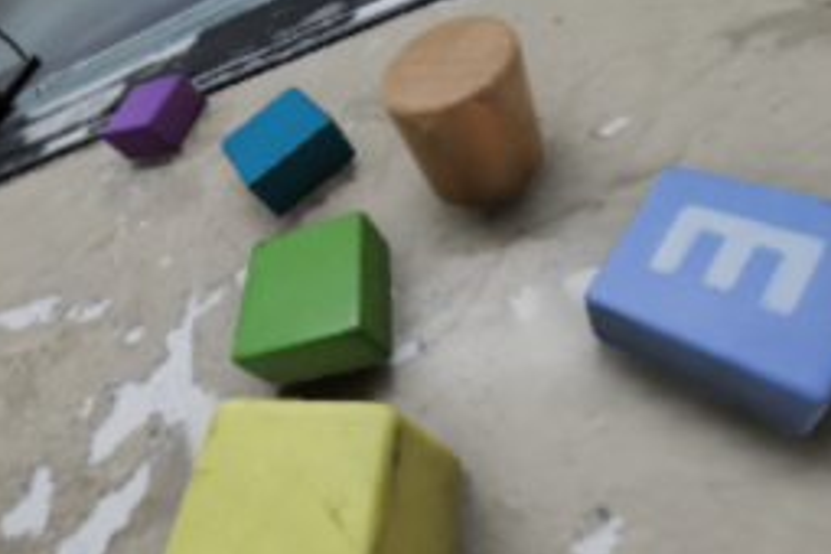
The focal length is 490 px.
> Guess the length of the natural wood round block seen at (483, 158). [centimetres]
4
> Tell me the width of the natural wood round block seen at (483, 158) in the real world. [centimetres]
3
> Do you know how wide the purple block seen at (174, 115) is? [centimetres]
4
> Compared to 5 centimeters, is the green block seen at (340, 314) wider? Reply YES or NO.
NO
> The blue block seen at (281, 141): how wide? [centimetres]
3
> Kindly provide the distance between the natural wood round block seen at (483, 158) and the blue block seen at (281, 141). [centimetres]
6
